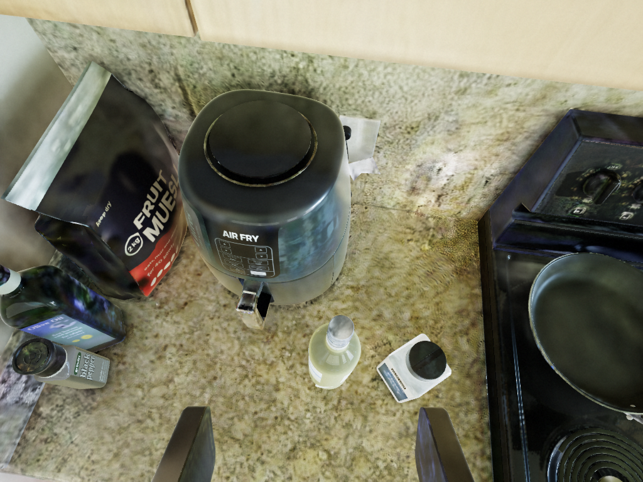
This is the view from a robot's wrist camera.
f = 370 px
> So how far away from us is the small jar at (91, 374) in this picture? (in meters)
about 0.619 meters
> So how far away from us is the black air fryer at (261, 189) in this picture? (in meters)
about 0.475 meters
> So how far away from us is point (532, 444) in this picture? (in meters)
about 0.595 meters
